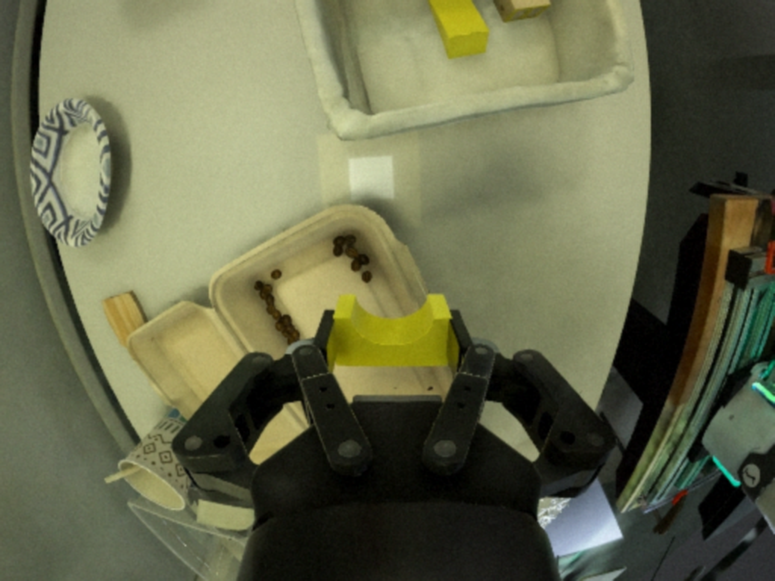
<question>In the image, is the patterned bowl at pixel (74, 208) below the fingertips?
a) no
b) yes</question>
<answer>a</answer>
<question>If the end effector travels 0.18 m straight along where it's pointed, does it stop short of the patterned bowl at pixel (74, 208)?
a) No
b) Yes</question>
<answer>a</answer>
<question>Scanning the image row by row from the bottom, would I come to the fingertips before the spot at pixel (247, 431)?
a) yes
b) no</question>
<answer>b</answer>
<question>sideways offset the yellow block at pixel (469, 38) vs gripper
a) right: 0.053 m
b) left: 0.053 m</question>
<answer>a</answer>
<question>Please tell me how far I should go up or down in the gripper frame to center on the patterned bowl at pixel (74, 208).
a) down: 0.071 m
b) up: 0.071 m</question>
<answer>b</answer>
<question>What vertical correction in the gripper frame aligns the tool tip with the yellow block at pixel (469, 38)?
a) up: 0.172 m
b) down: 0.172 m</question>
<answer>a</answer>
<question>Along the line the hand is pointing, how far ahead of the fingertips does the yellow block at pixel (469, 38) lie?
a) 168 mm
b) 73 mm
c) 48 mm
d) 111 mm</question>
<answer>b</answer>
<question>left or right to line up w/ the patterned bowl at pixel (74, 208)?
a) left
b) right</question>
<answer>a</answer>
